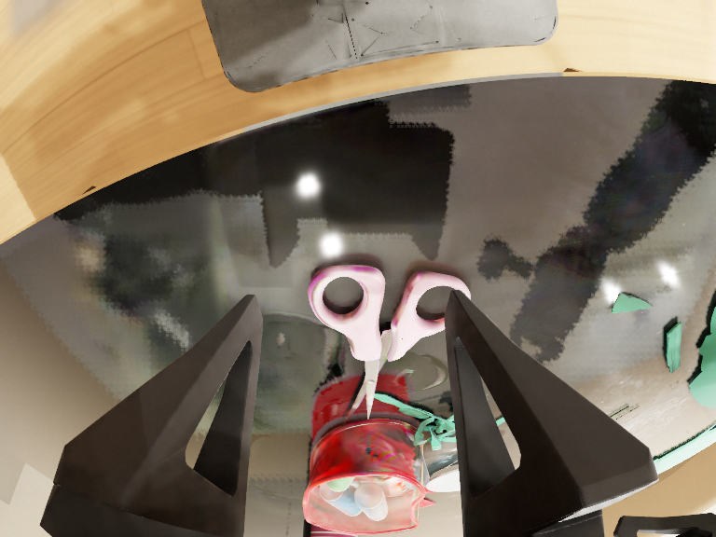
[INFO] required lateral move for the green triangular fabric scrap: Right
[INFO] lateral move to align with the green offcut strip located at (675, 363): Right by 22.6 cm
[INFO] the spot at (274, 166) axial distance ahead of gripper: 1.9 cm
[INFO] lateral move to align with the pink handled scissors: Right by 0.4 cm
[INFO] approach-axis distance from the jaw tips to the green triangular fabric scrap: 1.4 cm
[INFO] closer to gripper tips (the spot at (349, 150), the spot at (473, 111)): The spot at (349, 150)
